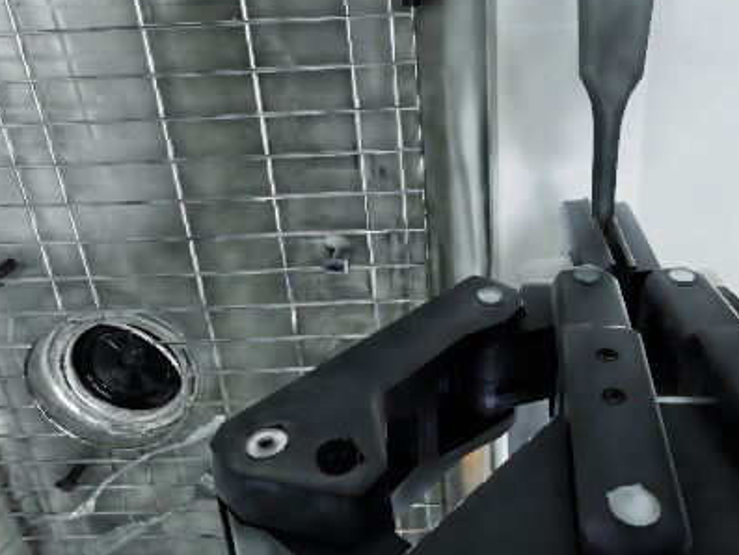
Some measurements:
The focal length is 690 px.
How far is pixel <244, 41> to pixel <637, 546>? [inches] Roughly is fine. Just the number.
16
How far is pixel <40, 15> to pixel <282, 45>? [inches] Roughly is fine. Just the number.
6
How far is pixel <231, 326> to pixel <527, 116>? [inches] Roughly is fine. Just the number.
15
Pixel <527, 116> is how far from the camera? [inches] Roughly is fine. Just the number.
7
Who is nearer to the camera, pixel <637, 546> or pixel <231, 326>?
pixel <637, 546>
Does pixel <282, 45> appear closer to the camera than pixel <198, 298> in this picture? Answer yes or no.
yes
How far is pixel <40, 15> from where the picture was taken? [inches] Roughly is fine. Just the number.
17
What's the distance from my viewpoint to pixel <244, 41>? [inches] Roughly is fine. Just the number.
17
